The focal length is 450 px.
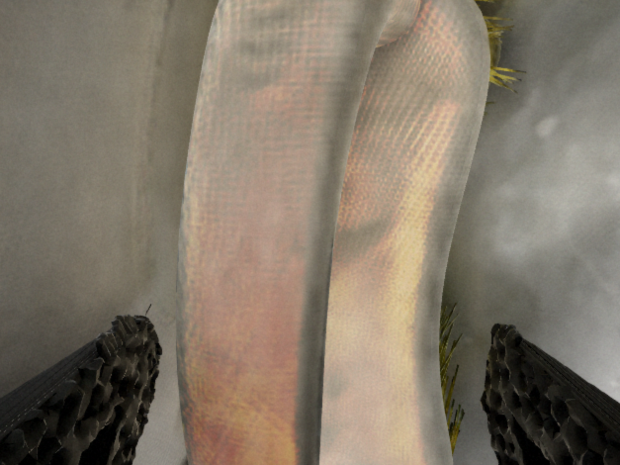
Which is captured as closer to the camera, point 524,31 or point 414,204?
point 414,204

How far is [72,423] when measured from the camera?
0.219ft

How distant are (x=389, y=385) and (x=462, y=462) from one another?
0.066 m

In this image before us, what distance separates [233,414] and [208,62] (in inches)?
2.26

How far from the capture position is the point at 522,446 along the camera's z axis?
0.266 ft

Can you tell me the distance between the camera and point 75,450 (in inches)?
2.67

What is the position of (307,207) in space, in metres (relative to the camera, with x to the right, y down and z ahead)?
(0.000, -0.004, 0.065)

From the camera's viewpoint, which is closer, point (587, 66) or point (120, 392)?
point (120, 392)

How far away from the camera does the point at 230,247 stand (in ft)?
0.225

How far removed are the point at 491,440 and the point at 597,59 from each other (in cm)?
9.2

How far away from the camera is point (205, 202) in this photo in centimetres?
7.1

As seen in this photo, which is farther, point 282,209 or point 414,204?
point 414,204

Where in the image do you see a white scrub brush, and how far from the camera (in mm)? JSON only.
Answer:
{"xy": [325, 201], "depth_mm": 66}

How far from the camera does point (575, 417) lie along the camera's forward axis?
6.5cm

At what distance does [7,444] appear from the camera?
5.5 cm

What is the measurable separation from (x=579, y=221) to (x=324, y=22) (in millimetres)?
91

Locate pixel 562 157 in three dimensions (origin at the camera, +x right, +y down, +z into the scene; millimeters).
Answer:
(65, -19, 117)

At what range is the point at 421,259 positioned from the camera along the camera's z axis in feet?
0.309
